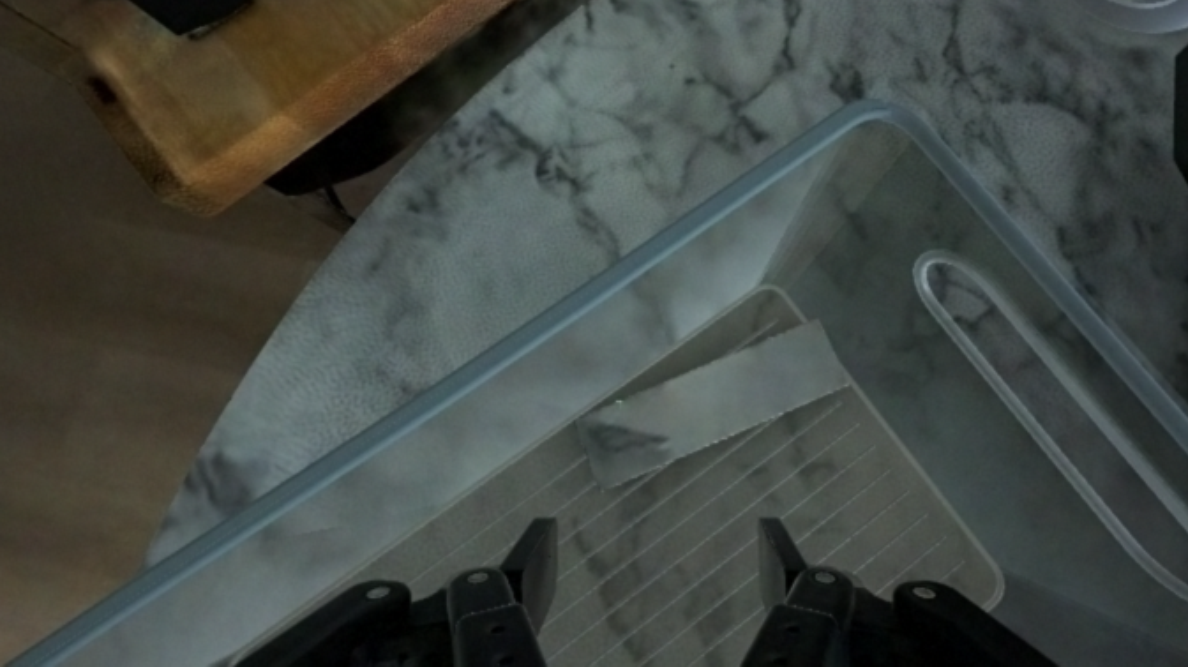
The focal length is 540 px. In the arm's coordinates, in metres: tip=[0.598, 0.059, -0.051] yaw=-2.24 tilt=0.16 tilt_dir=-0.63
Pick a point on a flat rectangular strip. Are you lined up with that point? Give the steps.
Flat rectangular strip: pixel (685, 426)
Going straight down, the gripper lands at: (659, 521)
Error right in the image ≈ 0.009 m
Error up in the image ≈ 0.034 m
Image right, in the arm's axes = (cos(yaw), sin(yaw)) = (cos(-2.24), sin(-2.24)) = (-0.620, -0.784)
Image up, in the arm's axes = (-sin(yaw), cos(yaw)) = (0.784, -0.620)
Move = error right × image right + error up × image up = 0.009 × (-0.620, -0.784) + 0.034 × (0.784, -0.620) = (0.021, -0.028) m
New position = tip + move = (0.598, 0.059) + (0.021, -0.028) = (0.619, 0.031) m
Length of the move = √(0.021² + (-0.028)²) = 0.035 m
Lined up (within 0.02 m)? 0.035 ≥ 0.02, so no
